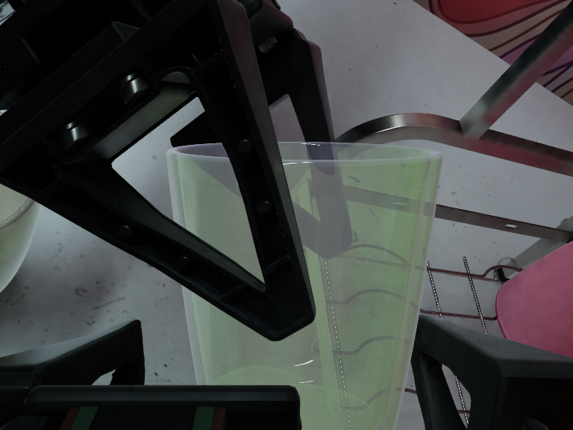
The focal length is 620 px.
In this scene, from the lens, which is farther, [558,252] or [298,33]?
[558,252]

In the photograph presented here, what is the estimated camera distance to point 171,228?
0.498 feet

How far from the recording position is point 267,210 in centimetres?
14.2

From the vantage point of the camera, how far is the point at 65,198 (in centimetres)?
14.8

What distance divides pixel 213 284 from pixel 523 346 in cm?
7.6

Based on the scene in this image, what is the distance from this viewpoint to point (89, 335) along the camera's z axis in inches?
6.80

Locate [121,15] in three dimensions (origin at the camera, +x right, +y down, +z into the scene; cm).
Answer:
(-3.8, -4.6, 14.1)

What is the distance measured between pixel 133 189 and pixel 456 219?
12.80 inches

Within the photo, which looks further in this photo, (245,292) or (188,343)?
(188,343)

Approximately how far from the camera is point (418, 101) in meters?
0.633

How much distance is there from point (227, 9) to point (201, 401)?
0.079 metres

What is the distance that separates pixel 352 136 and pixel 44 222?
201 mm

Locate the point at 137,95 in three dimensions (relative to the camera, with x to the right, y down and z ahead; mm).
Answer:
(-31, -25, 130)

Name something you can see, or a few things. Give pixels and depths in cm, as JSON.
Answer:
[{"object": "silver dish rack", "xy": [540, 51], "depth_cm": 31.6}]

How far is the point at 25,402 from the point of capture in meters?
0.115

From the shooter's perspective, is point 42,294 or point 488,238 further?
point 488,238

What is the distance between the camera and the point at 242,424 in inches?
4.55

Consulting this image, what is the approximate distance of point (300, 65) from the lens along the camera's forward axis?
0.734ft
